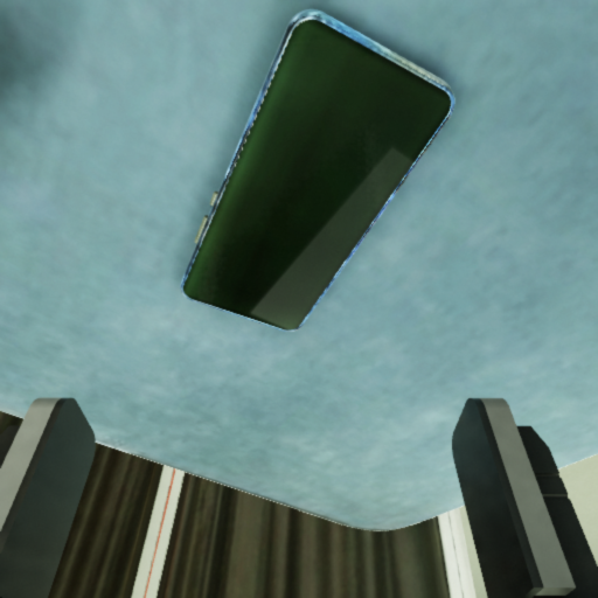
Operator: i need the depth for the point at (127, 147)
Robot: 0.222 metres
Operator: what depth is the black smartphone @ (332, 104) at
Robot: 0.197 metres
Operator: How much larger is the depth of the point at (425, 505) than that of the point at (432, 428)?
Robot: 0.103 metres
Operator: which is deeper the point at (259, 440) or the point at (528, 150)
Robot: the point at (259, 440)
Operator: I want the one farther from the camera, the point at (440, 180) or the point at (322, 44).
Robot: the point at (440, 180)
